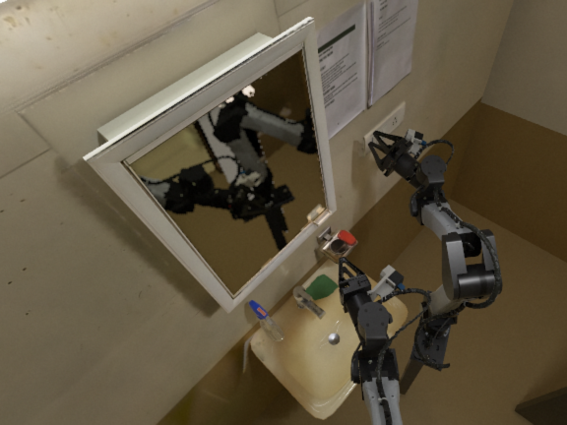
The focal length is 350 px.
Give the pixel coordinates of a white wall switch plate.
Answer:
(392, 118)

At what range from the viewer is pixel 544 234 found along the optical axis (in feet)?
6.369

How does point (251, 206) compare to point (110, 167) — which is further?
point (251, 206)

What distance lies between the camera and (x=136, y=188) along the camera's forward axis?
49.2cm

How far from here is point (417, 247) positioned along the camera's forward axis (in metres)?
2.197

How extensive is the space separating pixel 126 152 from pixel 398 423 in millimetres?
550

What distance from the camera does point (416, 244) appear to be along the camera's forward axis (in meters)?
2.210

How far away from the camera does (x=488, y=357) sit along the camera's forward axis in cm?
175.0

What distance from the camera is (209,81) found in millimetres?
489

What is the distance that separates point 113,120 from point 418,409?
185.4 centimetres

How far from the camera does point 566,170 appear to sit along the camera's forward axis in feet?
5.243

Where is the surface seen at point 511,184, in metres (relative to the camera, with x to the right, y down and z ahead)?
(1.322, -0.164, 1.897)

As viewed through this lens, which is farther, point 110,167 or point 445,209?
point 445,209

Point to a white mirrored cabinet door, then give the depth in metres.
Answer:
(245, 168), 0.626 metres

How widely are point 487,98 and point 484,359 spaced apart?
136.6cm

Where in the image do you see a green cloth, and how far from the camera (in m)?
(323, 290), 1.304 m

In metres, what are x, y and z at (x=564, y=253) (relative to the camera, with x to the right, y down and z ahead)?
(1.677, 0.245, 1.918)

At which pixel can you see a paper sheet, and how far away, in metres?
(393, 61), 0.948 metres

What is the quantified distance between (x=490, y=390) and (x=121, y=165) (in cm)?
198.3

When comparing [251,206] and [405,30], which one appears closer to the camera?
[251,206]

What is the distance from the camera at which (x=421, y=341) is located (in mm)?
926
